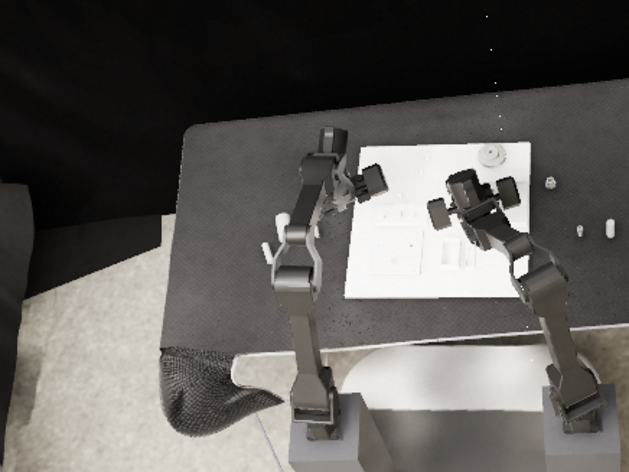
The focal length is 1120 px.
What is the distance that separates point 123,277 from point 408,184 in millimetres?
1315

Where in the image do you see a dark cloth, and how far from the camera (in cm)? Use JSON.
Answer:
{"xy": [106, 247], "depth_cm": 354.9}

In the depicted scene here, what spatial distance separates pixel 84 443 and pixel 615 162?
1.72 meters

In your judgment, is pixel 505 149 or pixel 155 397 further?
pixel 155 397

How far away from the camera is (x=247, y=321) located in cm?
239.3

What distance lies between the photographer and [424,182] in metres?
2.47

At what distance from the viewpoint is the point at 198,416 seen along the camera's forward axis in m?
2.42

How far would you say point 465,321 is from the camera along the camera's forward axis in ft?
7.49

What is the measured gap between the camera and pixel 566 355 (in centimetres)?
196.5

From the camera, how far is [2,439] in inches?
124.49

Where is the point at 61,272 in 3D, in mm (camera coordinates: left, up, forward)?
(790, -112, 3537)

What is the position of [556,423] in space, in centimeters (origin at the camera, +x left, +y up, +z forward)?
(-46.2, -35.9, 213.1)

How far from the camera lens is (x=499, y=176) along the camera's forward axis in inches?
95.77

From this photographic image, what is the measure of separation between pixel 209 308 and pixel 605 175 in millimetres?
900

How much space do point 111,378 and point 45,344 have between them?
0.862 ft

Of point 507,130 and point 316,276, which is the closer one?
point 316,276

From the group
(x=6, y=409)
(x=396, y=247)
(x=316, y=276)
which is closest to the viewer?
(x=316, y=276)

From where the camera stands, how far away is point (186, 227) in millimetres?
2553
